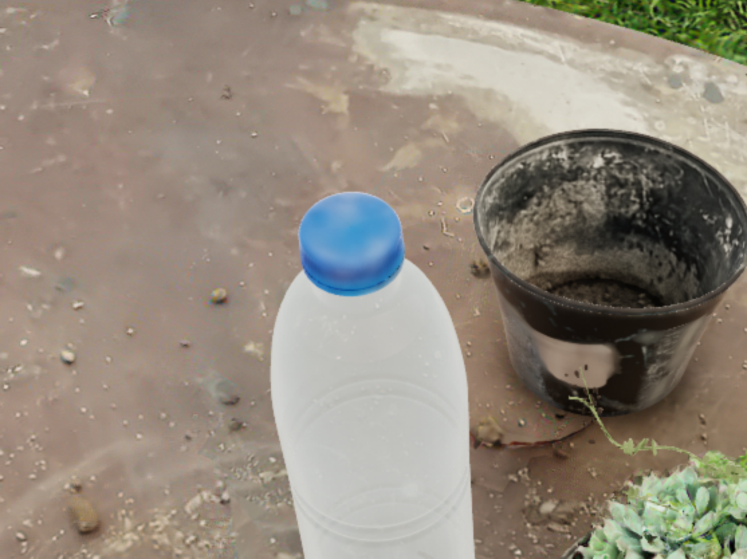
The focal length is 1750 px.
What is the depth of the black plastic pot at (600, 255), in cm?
81.2
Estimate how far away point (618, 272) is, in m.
0.863
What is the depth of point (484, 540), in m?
0.763
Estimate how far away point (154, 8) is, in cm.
102.3
